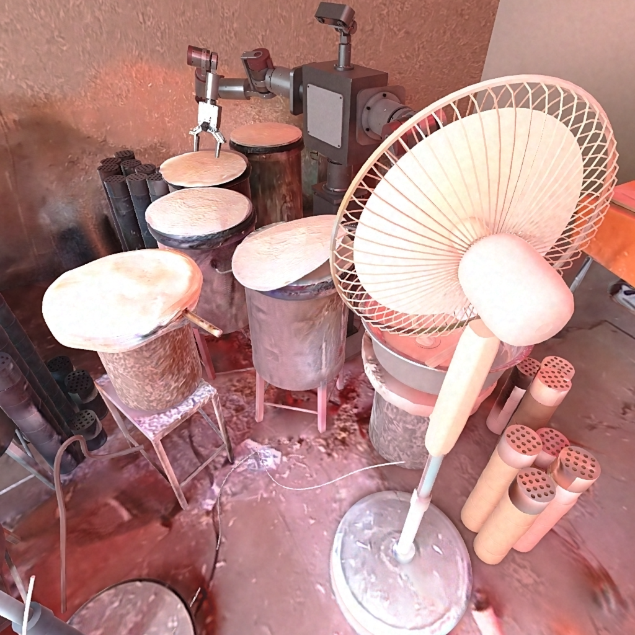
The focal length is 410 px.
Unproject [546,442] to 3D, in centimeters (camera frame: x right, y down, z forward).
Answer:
(68.3, 37.4, 122.9)

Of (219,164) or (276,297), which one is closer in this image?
(276,297)

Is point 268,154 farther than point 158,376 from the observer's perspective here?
Yes

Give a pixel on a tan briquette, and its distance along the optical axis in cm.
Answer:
(493, 538), 129.5 cm

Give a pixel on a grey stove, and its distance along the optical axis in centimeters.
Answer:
[298, 360], 144.1 centimeters

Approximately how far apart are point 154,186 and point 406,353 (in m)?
1.430

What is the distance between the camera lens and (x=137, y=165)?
6.833 feet

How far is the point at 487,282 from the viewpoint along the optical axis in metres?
0.583

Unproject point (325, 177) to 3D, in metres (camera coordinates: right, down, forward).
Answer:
(0.046, -0.776, 2.282)

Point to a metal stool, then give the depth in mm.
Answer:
[157, 425], 1257 mm

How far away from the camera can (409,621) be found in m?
1.223

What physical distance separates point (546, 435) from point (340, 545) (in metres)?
0.752

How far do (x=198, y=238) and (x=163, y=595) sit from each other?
1.136 metres

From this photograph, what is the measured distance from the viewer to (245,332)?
2.183 metres

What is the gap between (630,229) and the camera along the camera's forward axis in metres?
1.612

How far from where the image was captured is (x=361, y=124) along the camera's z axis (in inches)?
51.68

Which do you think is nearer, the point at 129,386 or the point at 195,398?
the point at 129,386

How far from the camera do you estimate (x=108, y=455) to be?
118.1cm

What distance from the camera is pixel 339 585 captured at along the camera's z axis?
130.5 cm

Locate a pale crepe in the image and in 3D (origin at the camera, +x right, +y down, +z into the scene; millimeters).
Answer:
(182, 211), at (-494, -387, 1504)

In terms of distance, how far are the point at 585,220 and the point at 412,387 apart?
1178mm
